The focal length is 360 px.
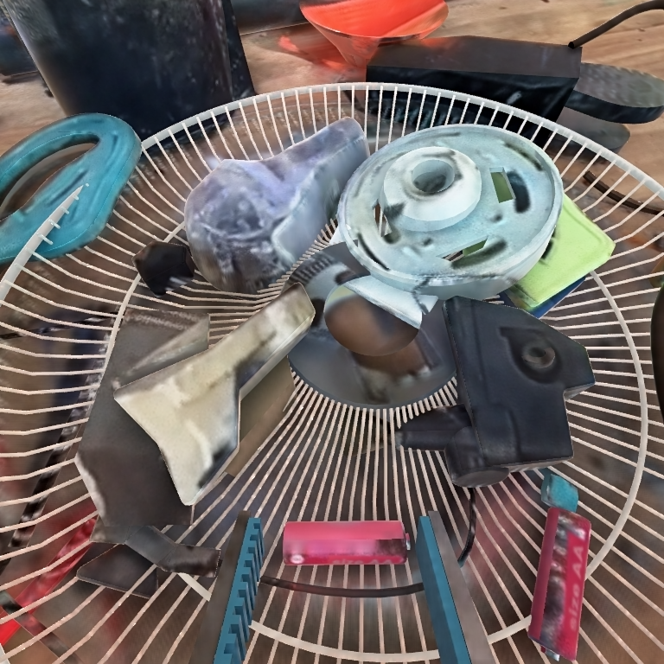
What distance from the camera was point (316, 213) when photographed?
0.20 meters

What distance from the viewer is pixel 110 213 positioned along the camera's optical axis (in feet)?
0.62

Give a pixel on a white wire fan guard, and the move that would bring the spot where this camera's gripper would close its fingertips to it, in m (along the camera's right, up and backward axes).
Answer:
(318, 361), offset (-0.008, 0.054, -0.036)

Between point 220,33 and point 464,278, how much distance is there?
0.24 m

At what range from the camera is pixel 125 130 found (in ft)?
0.66

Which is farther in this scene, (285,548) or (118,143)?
(118,143)

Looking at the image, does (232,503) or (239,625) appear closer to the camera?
(239,625)

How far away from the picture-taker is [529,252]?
0.16 m

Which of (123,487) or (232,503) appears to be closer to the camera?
(123,487)

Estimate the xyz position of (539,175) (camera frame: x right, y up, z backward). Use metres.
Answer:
(0.104, 0.078, -0.179)

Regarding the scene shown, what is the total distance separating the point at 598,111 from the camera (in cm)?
21.4

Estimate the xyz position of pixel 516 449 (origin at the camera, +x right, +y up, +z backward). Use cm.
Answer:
(6.9, -4.4, -13.3)

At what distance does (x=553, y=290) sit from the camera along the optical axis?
0.577 feet

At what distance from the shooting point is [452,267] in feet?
0.55

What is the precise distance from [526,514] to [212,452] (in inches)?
4.98

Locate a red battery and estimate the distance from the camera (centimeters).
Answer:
(383,543), 12.8 centimeters

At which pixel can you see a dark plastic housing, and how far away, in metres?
(496,437), 0.135 metres

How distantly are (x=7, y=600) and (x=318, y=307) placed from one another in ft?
0.50

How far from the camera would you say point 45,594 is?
13.3 centimetres

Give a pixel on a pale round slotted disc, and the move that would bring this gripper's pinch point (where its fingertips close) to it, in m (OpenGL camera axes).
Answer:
(430, 182), offset (0.049, 0.145, -0.069)

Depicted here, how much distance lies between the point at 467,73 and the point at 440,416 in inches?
8.74
